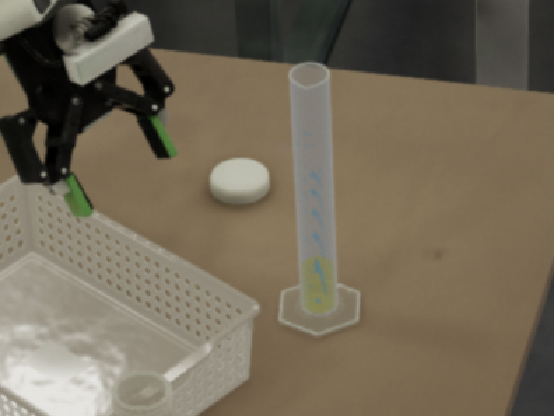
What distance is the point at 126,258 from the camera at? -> 2.73 metres
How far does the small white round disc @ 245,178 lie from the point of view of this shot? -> 2.79 metres
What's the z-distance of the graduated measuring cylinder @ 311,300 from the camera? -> 2.64 metres
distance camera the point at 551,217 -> 2.75 metres
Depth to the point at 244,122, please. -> 2.88 metres
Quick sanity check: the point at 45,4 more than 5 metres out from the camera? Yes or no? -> No
